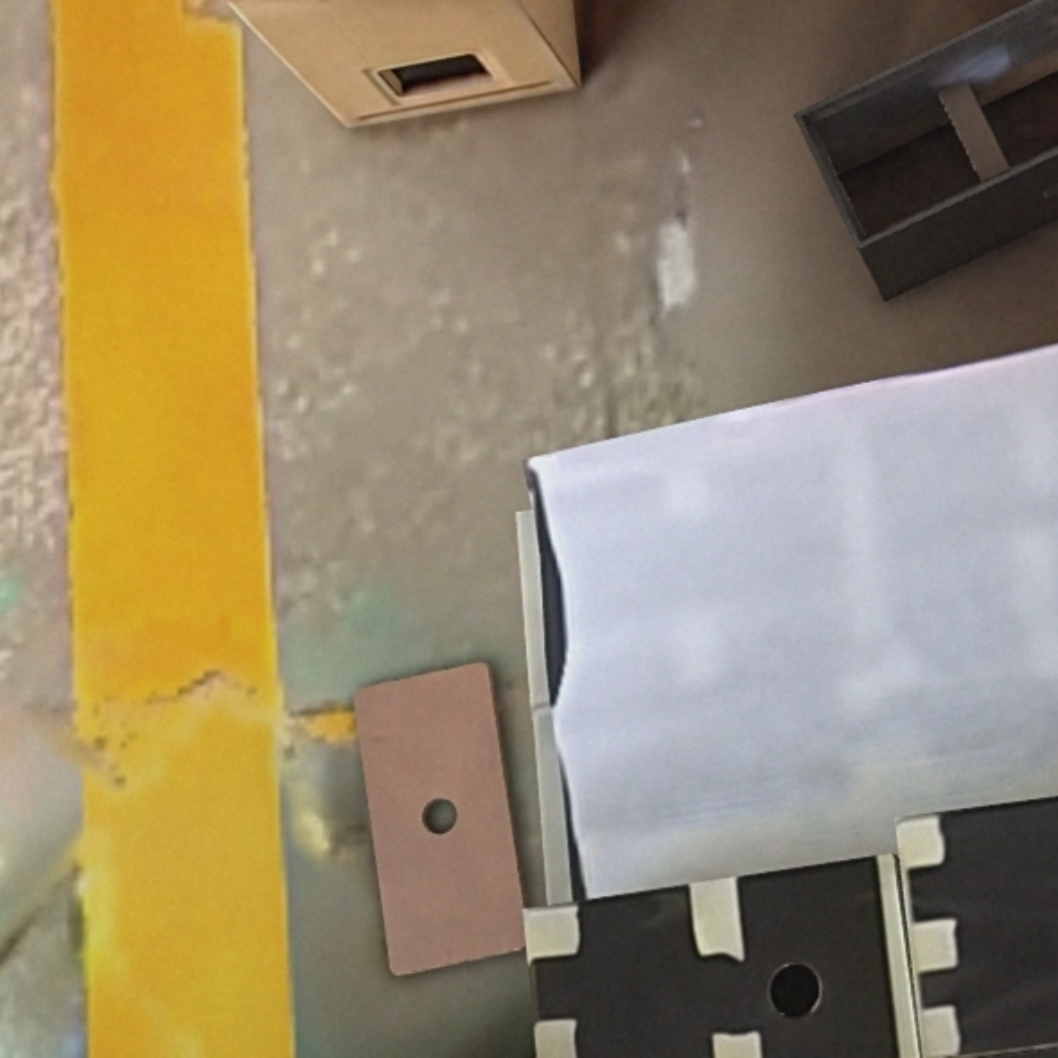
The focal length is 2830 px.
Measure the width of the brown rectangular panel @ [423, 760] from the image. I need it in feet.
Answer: about 0.3 ft
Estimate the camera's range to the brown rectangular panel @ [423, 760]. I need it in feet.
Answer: about 6.6 ft
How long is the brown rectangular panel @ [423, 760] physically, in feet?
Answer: about 0.7 ft
